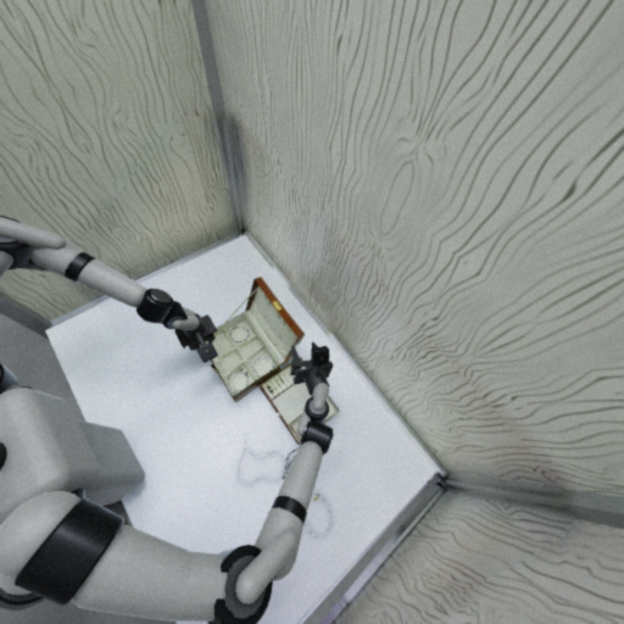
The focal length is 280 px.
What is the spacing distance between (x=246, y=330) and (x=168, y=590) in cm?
72.2

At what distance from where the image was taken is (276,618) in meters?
0.680

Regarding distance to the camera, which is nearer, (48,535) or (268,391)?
(48,535)

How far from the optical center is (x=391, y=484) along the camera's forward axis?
33.23 inches

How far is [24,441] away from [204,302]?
26.34 inches

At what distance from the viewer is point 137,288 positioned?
2.075 ft

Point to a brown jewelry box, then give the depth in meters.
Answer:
[274,343], 0.928 meters

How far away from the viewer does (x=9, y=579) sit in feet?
1.030

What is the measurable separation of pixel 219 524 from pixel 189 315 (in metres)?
0.562

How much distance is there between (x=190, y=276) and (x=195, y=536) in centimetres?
82.6

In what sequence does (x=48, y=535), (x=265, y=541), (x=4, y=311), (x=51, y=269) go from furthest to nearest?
(x=4, y=311) > (x=51, y=269) > (x=265, y=541) > (x=48, y=535)

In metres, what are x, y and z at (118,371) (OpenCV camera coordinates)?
(-0.615, 0.188, 0.901)

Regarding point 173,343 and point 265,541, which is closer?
point 265,541

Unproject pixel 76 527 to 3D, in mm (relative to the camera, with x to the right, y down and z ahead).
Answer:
(-276, 252, 331)

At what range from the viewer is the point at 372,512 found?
2.640 feet

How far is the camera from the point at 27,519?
1.042 ft

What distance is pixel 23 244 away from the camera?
0.532 m

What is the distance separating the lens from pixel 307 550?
74.8 centimetres
